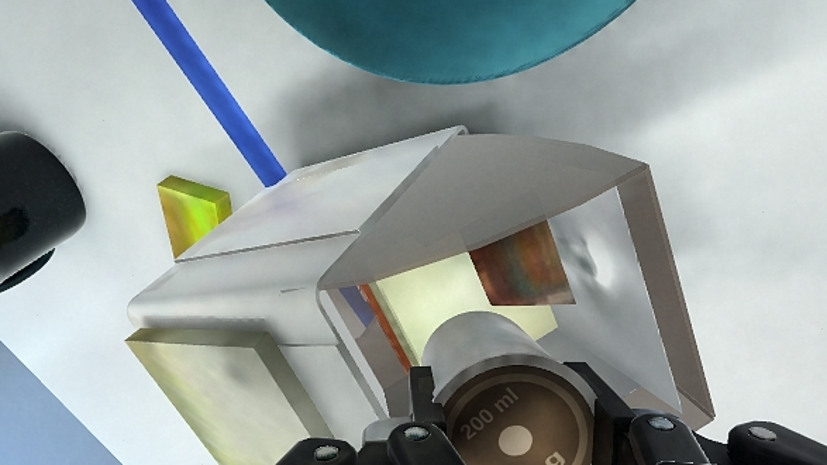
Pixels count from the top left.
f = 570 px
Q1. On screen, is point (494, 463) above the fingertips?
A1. No.

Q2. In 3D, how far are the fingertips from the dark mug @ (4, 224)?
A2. The distance from the fingertips to the dark mug @ (4, 224) is 40.3 centimeters.

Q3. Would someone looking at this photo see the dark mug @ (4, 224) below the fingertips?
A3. No.

